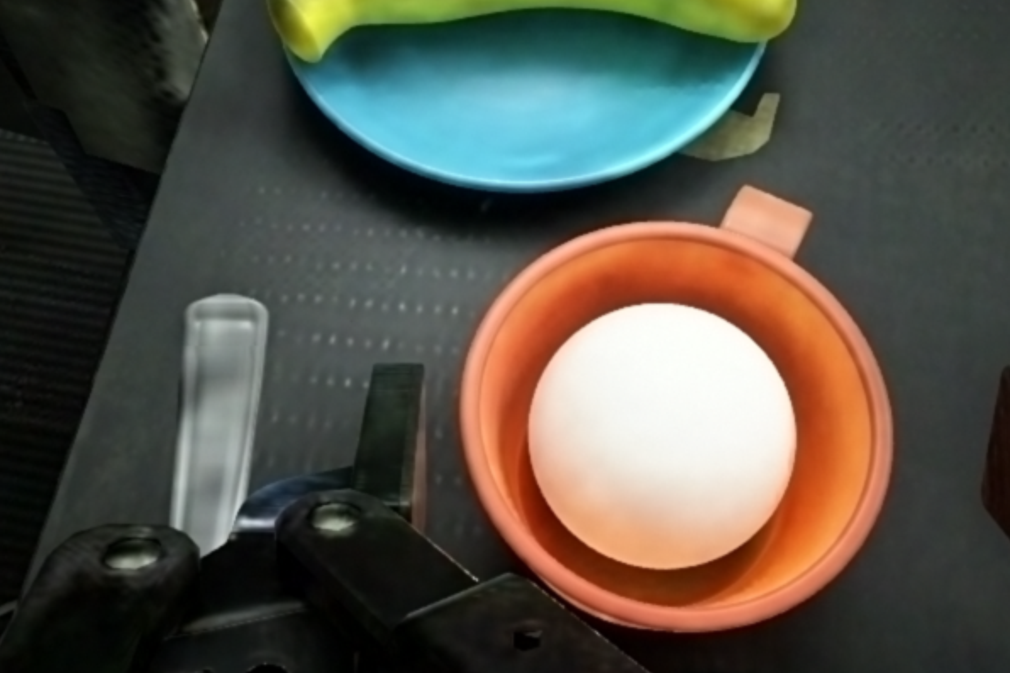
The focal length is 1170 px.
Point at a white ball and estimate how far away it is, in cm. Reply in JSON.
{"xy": [671, 409], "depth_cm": 15.9}
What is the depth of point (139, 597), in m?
0.102
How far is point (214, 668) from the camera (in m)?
0.109
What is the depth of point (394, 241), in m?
0.221
